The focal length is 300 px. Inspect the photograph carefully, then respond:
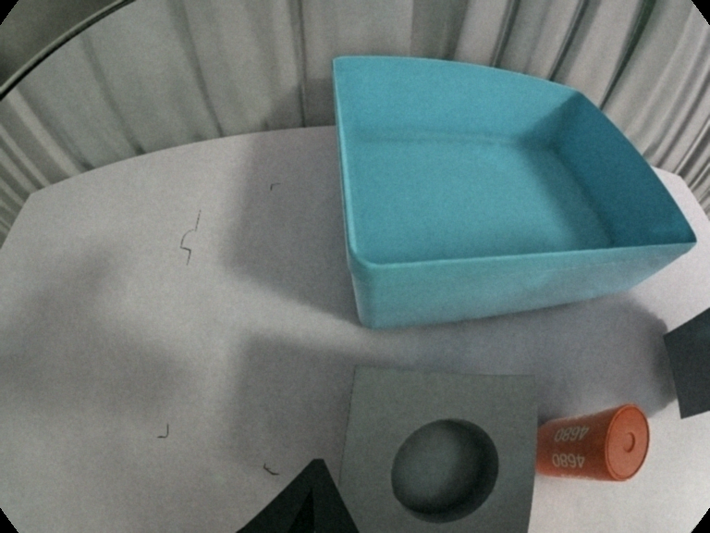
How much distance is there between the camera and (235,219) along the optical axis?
0.886 feet

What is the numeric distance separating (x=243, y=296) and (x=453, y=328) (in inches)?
6.64

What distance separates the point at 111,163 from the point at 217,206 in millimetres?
278

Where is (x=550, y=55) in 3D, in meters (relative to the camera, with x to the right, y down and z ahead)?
(0.250, -0.269, 0.251)

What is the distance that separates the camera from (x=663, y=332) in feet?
0.66

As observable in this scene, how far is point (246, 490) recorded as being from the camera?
0.15 metres

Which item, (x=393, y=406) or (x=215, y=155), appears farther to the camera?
(x=215, y=155)

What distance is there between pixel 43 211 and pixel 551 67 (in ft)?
2.65

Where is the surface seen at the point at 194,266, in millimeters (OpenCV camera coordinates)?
(-146, 0, 243)

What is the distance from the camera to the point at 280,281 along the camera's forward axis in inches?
9.29

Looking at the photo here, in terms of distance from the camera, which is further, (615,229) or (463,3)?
(615,229)

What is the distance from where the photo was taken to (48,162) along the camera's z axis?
295 millimetres

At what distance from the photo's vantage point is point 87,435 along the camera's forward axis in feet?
0.50

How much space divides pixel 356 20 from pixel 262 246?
0.838 feet

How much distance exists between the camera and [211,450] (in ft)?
0.54

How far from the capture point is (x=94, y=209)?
0.941 ft

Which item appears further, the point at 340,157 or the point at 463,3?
the point at 463,3
